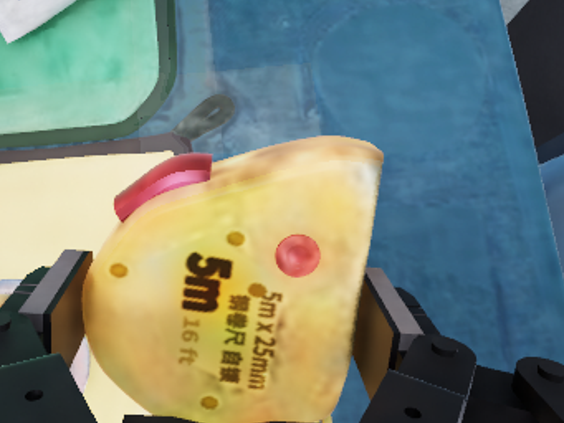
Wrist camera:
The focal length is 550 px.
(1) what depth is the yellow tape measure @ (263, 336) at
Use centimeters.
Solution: I'd estimate 13.9 cm.
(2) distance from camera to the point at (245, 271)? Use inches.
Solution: Roughly 5.2 in.
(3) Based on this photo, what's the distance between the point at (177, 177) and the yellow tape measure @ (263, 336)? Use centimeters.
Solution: 4.5 cm or so.
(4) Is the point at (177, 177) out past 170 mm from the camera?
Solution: no
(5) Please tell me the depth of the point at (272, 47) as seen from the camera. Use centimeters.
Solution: I'd say 32.6 cm.
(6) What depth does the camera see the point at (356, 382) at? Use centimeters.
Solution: Depth: 29.7 cm.
